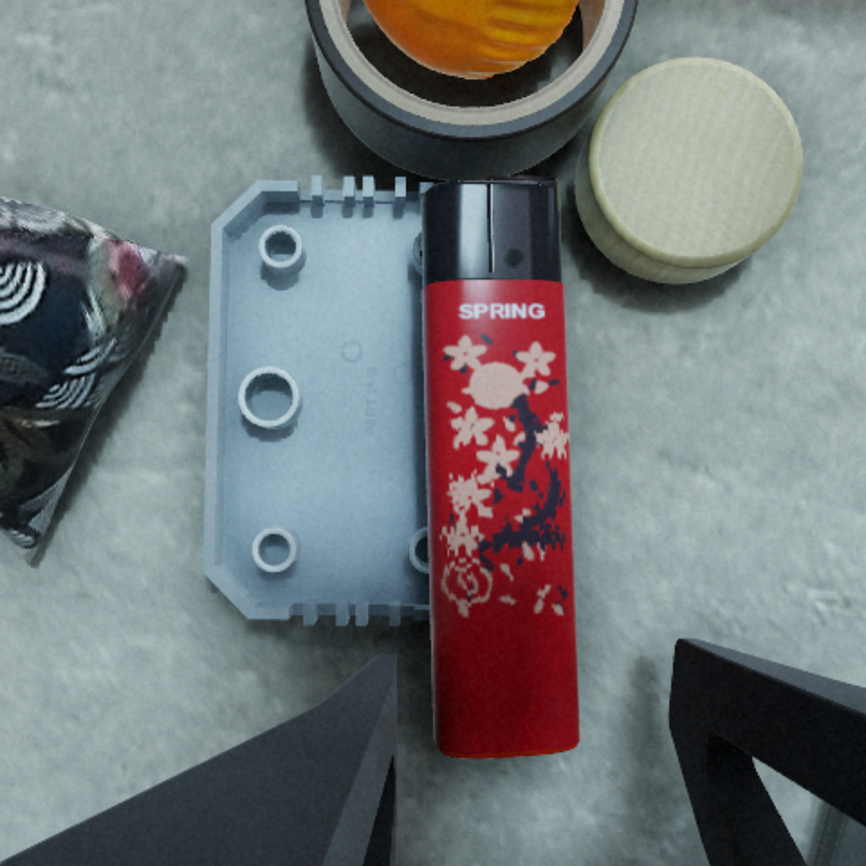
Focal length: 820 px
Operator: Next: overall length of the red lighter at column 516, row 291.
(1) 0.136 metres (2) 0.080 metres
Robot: 2
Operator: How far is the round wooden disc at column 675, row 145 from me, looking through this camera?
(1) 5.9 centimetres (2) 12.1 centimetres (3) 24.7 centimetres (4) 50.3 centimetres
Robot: 2
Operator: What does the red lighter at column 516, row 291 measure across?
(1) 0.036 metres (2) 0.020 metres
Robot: 2
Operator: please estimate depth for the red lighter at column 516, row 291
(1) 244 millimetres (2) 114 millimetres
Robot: 2
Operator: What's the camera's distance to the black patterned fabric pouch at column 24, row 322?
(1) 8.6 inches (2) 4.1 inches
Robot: 2
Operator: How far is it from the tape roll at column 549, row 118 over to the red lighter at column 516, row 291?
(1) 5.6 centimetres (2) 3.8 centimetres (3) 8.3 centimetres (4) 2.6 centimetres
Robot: 4
